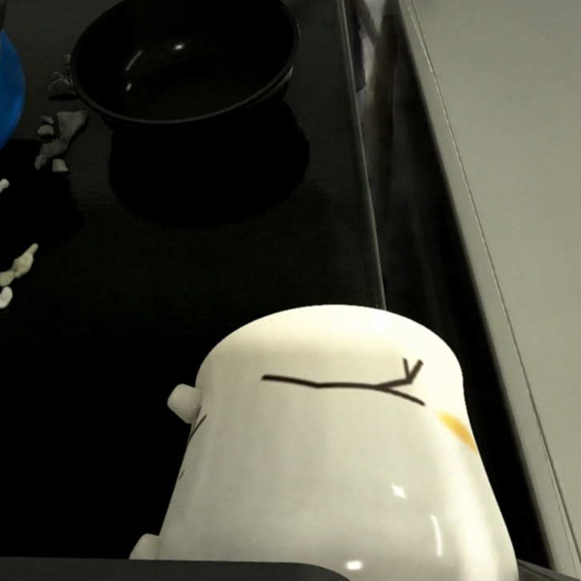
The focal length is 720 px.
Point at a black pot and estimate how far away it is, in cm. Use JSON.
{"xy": [174, 82], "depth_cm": 57.4}
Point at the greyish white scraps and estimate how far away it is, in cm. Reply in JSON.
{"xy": [70, 127], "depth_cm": 53.9}
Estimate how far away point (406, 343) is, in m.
0.153
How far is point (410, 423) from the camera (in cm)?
13.6
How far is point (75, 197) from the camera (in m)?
0.497
